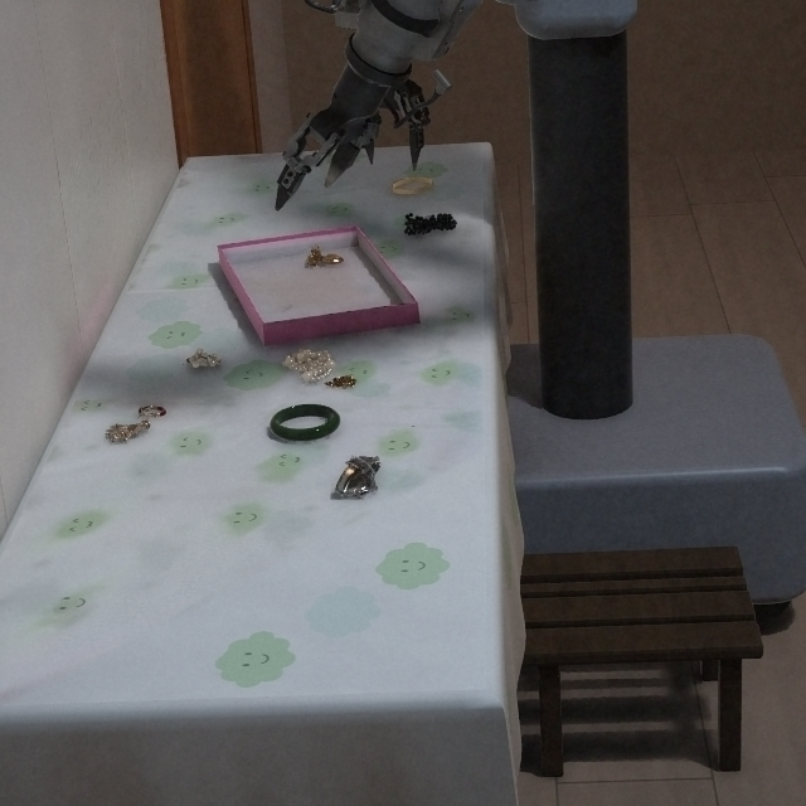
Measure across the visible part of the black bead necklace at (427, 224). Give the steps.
True span ≈ 7.1 cm
Edges: (405, 224), (455, 224)
Span in pixels = 455 − 405 = 50 px
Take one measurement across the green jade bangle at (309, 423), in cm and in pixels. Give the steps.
True span ≈ 7.6 cm
Edges: (269, 423), (339, 423)
Span in pixels = 339 − 269 = 70 px
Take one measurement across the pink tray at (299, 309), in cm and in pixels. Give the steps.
True span ≈ 20.2 cm
Edges: (236, 296), (395, 273)
Span in pixels = √((395 − 236)² + (296 − 273)²) = 161 px
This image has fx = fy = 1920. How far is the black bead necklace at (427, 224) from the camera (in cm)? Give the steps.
Distance = focal length × true span ÷ span in pixels = 1920 × 7.1 ÷ 50 = 272.6 cm
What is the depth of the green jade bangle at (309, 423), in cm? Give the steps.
Distance = focal length × true span ÷ span in pixels = 1920 × 7.6 ÷ 70 = 208.5 cm
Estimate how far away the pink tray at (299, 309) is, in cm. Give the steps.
Distance = focal length × true span ÷ span in pixels = 1920 × 20.2 ÷ 161 = 240.9 cm
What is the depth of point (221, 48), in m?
3.513
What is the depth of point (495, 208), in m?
2.831
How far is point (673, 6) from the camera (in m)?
4.517
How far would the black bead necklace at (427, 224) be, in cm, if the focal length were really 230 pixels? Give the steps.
Distance = focal length × true span ÷ span in pixels = 230 × 7.1 ÷ 50 = 32.7 cm
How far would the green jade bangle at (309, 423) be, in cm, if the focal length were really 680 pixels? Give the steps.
Distance = focal length × true span ÷ span in pixels = 680 × 7.6 ÷ 70 = 73.8 cm
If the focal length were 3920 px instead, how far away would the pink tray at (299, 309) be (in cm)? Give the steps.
Distance = focal length × true span ÷ span in pixels = 3920 × 20.2 ÷ 161 = 491.8 cm
